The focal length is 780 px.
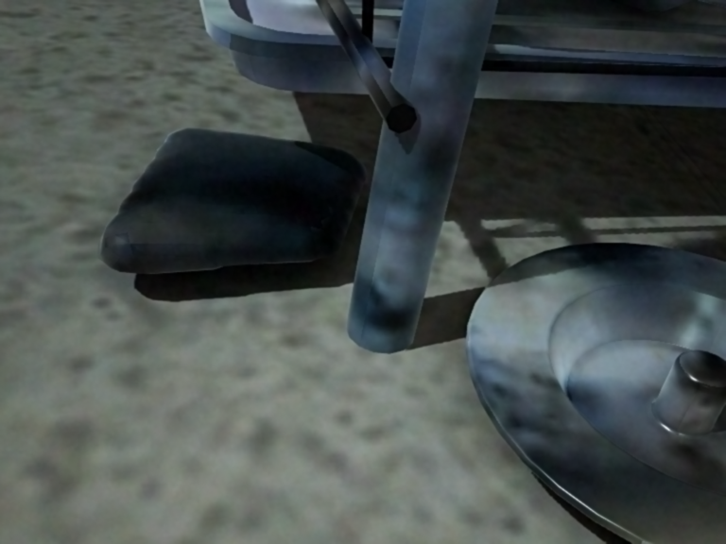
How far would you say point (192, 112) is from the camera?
21.2cm

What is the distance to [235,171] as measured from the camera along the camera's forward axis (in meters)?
0.152

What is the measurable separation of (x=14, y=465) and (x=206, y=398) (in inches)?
1.18

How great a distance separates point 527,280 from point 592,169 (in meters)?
0.081

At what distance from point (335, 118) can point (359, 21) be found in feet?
0.128

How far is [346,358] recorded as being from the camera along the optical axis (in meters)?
0.140

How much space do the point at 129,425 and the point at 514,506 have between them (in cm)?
6.0

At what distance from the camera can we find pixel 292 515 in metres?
0.112

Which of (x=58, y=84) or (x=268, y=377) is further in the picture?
(x=58, y=84)

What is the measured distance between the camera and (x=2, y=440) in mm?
116

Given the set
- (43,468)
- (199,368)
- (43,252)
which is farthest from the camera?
(43,252)

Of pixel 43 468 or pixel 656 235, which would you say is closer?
pixel 43 468

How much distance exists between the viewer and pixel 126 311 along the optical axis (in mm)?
143

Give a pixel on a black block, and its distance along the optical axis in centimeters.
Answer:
(306, 185), 15.5 centimeters

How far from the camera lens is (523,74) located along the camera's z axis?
15.9cm

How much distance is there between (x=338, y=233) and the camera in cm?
15.5

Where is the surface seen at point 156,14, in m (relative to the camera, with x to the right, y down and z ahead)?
(-0.071, -0.089, 0.270)

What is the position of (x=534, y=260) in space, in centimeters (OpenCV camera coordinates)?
(3.3, -0.2, 15.2)
